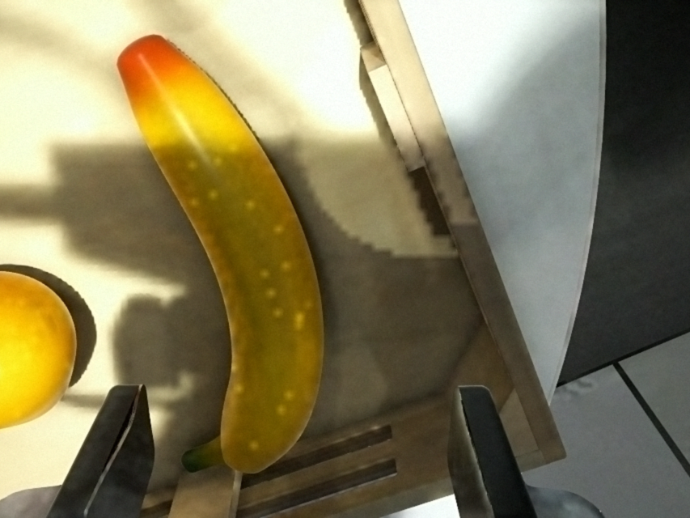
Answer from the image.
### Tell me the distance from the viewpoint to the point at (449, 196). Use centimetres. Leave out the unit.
18.7

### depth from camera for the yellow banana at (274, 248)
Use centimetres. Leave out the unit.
21.3

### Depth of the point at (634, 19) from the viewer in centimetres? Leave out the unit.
92.8

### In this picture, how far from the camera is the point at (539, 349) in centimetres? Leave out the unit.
27.6

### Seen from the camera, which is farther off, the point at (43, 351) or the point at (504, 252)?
point at (504, 252)

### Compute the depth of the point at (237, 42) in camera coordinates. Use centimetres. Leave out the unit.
21.2

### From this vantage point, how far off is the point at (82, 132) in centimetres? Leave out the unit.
22.4

